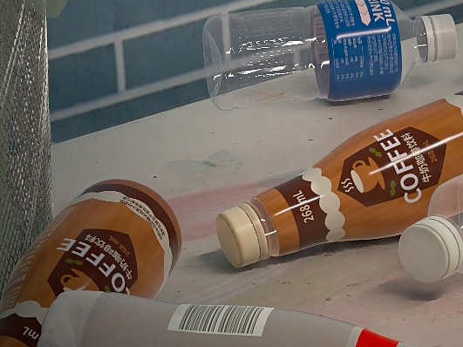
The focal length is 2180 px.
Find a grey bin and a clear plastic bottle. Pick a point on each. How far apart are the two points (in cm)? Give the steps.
Grey bin: pixel (39, 114), depth ≈ 102.6 cm
Clear plastic bottle: pixel (246, 61), depth ≈ 135.3 cm
Gap across the image ≈ 8.9 cm
Depth gap = 135.3 − 102.6 = 32.7 cm
Straight-line distance = √(gap across the image² + depth gap²) = √(8.9² + 32.7²) = 33.9 cm
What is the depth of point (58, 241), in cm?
97.7
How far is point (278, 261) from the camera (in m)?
1.106
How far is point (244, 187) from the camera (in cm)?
123.2
